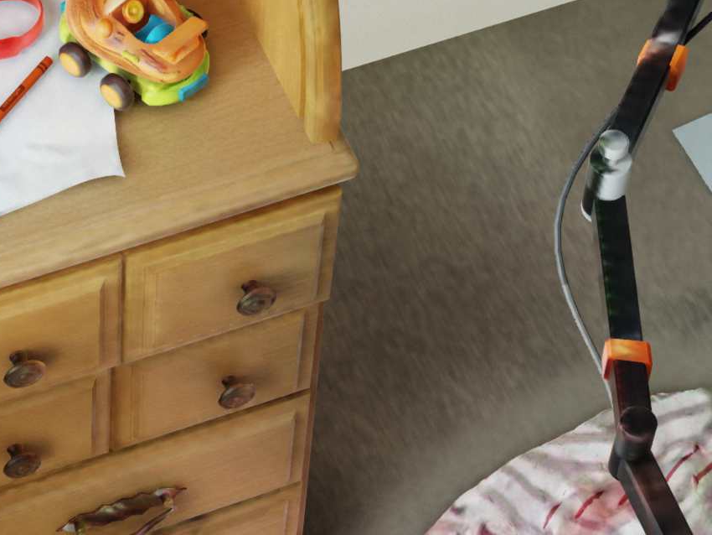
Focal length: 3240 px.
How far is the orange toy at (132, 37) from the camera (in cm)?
252.5
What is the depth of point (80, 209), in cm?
236.6
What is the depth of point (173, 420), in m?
2.621
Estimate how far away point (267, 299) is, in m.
2.459
